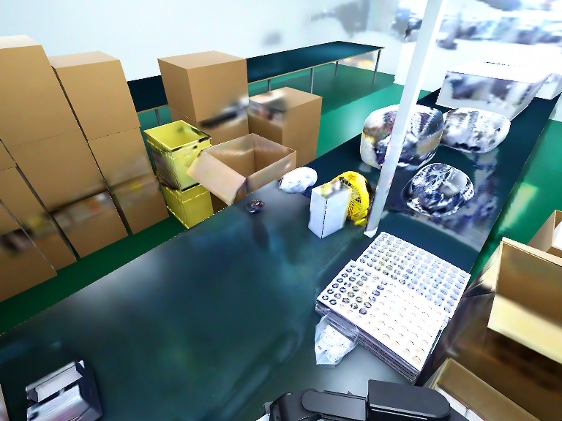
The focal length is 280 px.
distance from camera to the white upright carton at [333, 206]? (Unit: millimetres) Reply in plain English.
The white upright carton at [333, 206] is at a depth of 1372 mm.
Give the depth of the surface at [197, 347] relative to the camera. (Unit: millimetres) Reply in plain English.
Measured from the camera, the surface at [197, 347] is 1033 mm away.
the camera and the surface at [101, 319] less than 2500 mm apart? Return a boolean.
True
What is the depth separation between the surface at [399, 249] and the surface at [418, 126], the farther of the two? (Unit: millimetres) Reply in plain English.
Behind the surface at [399, 249], at a greater camera distance, sits the surface at [418, 126], by 609 mm.
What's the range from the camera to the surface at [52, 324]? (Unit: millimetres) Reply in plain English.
Measured from the camera, the surface at [52, 324] is 1094 mm away.
